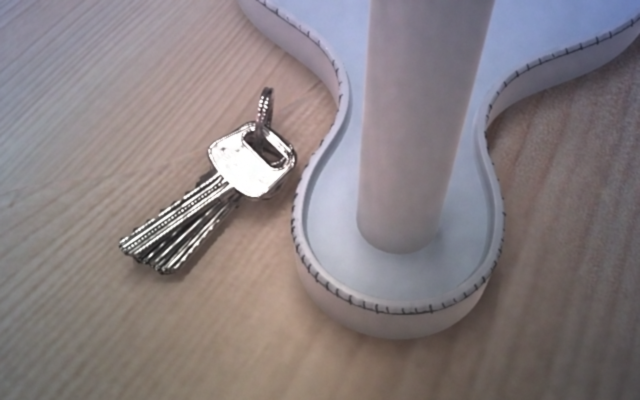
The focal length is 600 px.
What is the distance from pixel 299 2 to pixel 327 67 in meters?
0.032

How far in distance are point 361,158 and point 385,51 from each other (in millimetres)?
33

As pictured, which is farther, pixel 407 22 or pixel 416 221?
pixel 416 221

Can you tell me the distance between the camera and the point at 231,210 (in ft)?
0.544

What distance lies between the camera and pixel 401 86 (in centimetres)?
10.4

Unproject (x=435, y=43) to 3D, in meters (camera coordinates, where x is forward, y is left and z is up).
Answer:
(0.096, -0.018, 0.025)

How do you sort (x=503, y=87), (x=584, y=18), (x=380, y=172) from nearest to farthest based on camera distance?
(x=380, y=172) < (x=503, y=87) < (x=584, y=18)

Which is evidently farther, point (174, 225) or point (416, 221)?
point (174, 225)

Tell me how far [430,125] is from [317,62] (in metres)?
0.095

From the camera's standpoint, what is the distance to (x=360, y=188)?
0.448 feet

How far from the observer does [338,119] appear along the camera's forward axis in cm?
16.8

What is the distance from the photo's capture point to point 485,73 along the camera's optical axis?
184 mm

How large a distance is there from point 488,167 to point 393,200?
4.0cm

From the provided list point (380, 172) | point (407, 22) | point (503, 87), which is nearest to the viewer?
point (407, 22)

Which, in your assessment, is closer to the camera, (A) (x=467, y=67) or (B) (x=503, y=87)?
(A) (x=467, y=67)

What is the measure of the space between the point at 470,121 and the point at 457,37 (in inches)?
3.12

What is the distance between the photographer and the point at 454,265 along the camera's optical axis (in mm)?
142

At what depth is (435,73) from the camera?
10.0cm

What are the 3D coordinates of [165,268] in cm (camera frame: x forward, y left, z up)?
(15.2, 3.9, -1.7)

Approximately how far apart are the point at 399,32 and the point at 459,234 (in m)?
0.066

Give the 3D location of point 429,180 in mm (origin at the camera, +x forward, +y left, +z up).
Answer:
(123, -22, 4)

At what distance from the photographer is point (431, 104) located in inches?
4.17

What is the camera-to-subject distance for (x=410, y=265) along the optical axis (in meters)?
0.142
